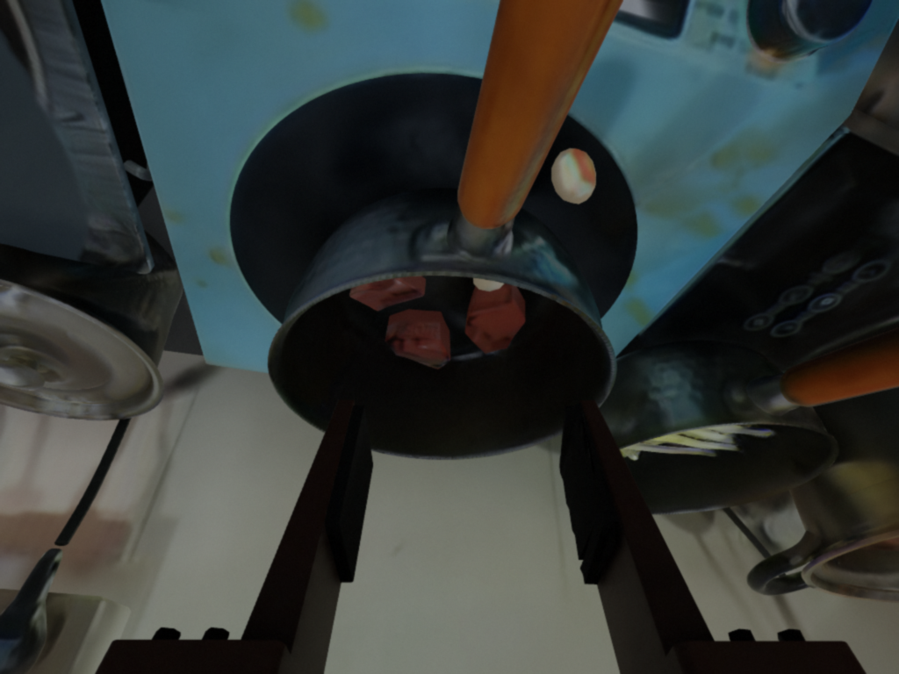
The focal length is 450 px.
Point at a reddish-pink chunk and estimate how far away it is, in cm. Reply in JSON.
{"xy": [420, 330], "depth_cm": 30.6}
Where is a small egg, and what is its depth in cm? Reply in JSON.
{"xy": [570, 181], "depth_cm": 22.1}
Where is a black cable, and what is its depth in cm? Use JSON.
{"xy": [111, 447], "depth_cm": 38.0}
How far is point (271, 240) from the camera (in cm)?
27.5
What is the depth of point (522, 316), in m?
0.287
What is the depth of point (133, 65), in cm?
19.8
